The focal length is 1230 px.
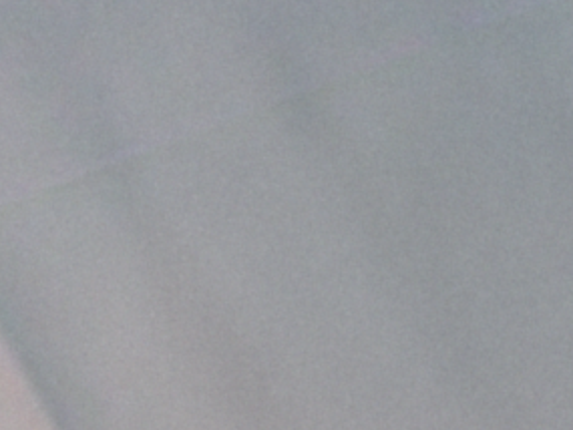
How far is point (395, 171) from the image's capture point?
248mm

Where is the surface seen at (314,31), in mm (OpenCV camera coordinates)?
(6, -37, 252)

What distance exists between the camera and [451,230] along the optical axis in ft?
0.807

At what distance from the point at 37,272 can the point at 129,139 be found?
0.112 feet

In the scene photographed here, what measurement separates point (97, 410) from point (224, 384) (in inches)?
1.07

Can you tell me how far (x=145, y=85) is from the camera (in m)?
0.256

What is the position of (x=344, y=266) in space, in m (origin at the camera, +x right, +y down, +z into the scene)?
(0.012, 0.010, 0.248)

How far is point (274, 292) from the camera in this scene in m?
0.249

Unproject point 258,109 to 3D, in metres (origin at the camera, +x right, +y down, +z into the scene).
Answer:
(-0.006, -0.022, 0.252)

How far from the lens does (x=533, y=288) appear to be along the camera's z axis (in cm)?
24.3

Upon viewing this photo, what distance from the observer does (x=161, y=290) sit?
25.2 centimetres

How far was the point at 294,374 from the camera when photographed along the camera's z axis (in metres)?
0.247

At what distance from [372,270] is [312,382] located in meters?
0.026

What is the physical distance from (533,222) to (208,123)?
0.222 feet

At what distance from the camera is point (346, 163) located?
249mm

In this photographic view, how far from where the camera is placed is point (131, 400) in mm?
251
